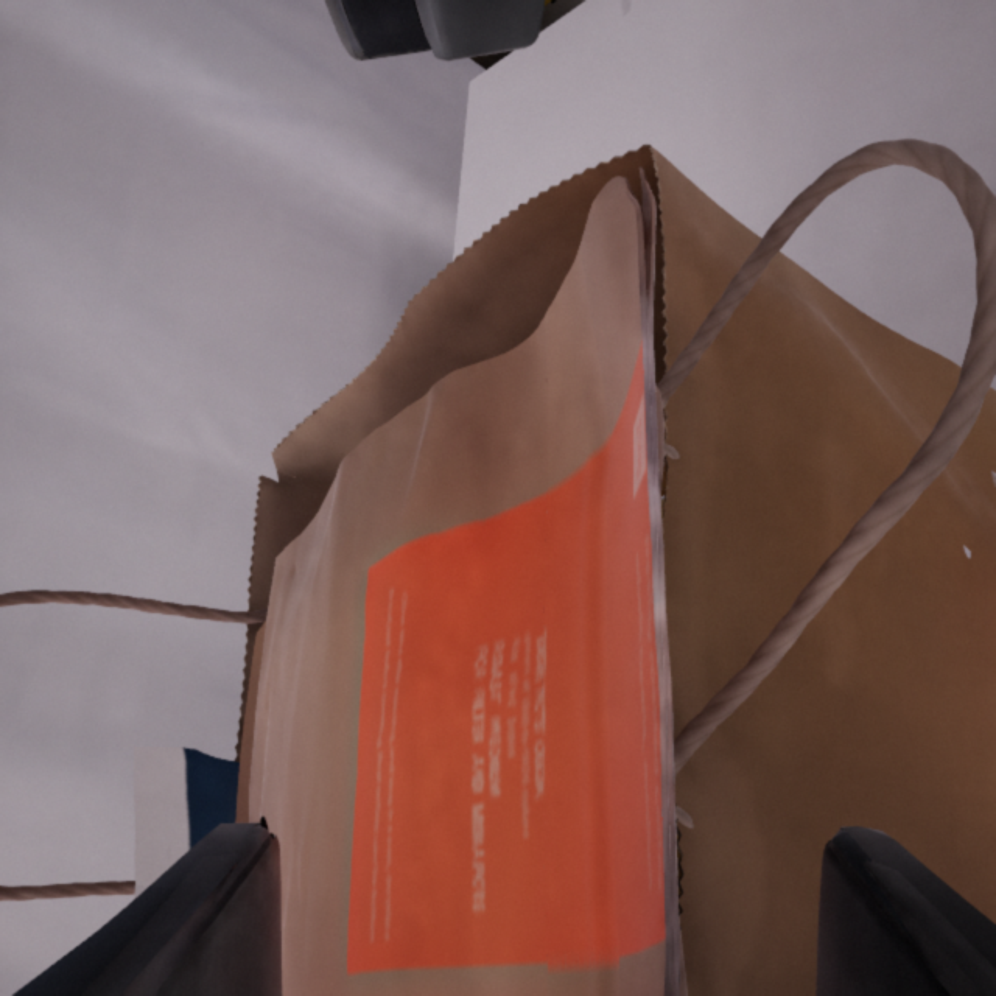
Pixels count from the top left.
is the gripper right of the spot at (x=769, y=976) -> Nope
is the gripper right of the spot at (x=836, y=378) -> Nope
is the gripper right of the spot at (x=469, y=682) -> Yep
remaining gripper advance to the spot at (x=469, y=682)? I need it in centimetres. -> 4.6 centimetres
